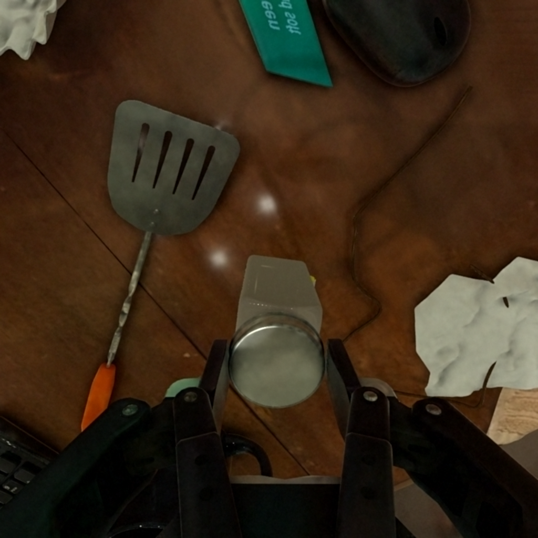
### You're looking through the wrist camera. How would you move to aim straight at the dark cord at (443,126)?
(A) 0.109 m to the left, 0.108 m up
(B) 0.109 m to the left, 0.108 m down
(C) 0.109 m to the right, 0.108 m down
(D) 0.109 m to the right, 0.108 m up
(D)

### The flat green packet at (290,37): offset from the fingertips, in the hand frame?
(A) 0.009 m to the right, 0.154 m down, 0.087 m forward
(B) 0.009 m to the right, 0.154 m up, 0.087 m forward
(B)

### In the image from the wrist camera, what shift lines the gripper up on the spatula at (176,210)?
(A) 0.066 m to the right, 0.054 m up
(B) 0.066 m to the left, 0.054 m up
(C) 0.066 m to the right, 0.054 m down
(D) 0.066 m to the left, 0.054 m down
(B)

### find the forward offset of the white crumpled paper towel at (466,318) from the fingertips along the tool axis
(A) 0.080 m
(B) 0.134 m
(A)

### sideways move needed to align with the white crumpled paper towel at (466,318)?
(A) 0.139 m to the left
(B) 0.139 m to the right
(B)

### In the approach direction, what's the distance between the fingertips and the dark cord at (443,126)?
(A) 0.162 m
(B) 0.095 m
(B)

### Still short of the spatula at (176,210) after the jaws advance 0.04 m straight ahead?
(A) Yes
(B) No
(A)

